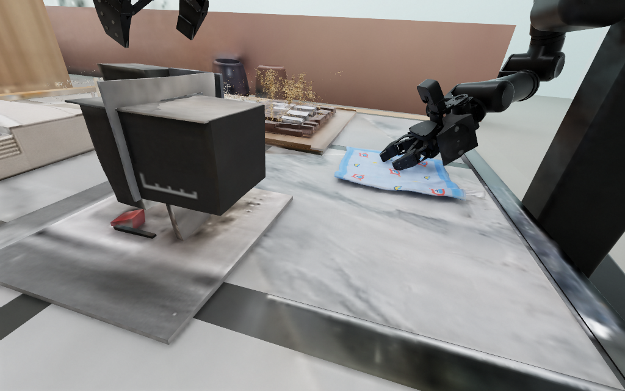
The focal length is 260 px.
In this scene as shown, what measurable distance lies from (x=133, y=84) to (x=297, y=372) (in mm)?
306

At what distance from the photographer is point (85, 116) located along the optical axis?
0.886ft

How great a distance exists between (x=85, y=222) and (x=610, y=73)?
932mm

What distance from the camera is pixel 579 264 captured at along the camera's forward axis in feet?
1.981

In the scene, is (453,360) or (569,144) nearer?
(453,360)

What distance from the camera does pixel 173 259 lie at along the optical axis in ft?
1.081

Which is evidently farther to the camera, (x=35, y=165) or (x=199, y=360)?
(x=35, y=165)

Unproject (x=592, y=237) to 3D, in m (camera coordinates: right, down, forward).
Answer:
(0.609, 0.092, 0.572)

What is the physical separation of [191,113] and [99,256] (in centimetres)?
23.0

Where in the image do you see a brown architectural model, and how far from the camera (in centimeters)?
[303, 128], 83.0 centimeters

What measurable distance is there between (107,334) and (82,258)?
0.413 ft

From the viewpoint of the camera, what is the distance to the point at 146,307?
10.58 inches

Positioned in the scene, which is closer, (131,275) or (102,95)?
(102,95)

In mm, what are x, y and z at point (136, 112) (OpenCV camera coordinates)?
(-157, -74, 235)

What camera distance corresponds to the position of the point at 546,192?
1.987 feet

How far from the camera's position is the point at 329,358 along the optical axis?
24.4cm

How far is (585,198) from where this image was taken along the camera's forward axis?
55.0 centimetres

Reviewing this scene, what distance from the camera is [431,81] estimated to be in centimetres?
58.3
